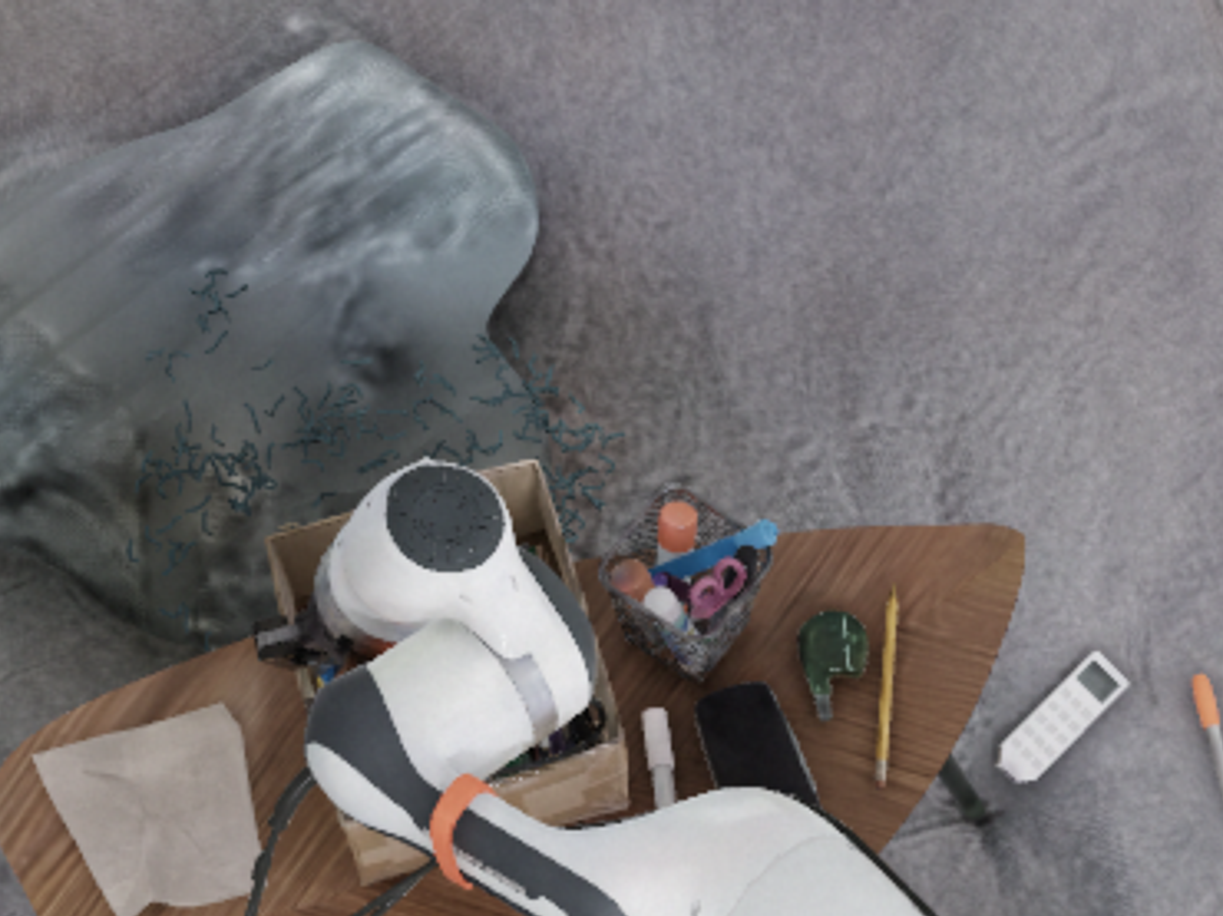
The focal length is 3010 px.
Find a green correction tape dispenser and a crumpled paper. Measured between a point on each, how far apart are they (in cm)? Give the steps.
Green correction tape dispenser: pixel (821, 636), depth ≈ 217.7 cm
Crumpled paper: pixel (140, 825), depth ≈ 210.6 cm
Difference in the image plane ≈ 49.5 cm
Depth difference = 217.7 - 210.6 = 7.1 cm
Total distance = √(difference in the image plane² + depth difference²) = √(49.5² + 7.1²) = 50.0 cm
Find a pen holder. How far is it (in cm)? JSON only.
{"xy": [718, 636], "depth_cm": 210.6}
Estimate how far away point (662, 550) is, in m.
2.12
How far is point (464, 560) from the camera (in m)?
1.74
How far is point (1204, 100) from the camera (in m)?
2.91
